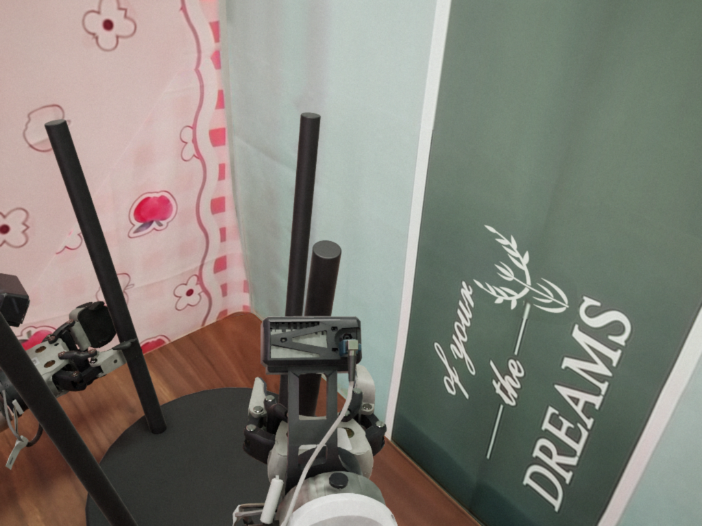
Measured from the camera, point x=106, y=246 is 75.5cm away.
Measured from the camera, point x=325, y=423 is 43.4cm away.
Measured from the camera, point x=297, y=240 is 76.5cm away.
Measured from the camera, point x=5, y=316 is 69.8cm away.
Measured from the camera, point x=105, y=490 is 65.7cm away.
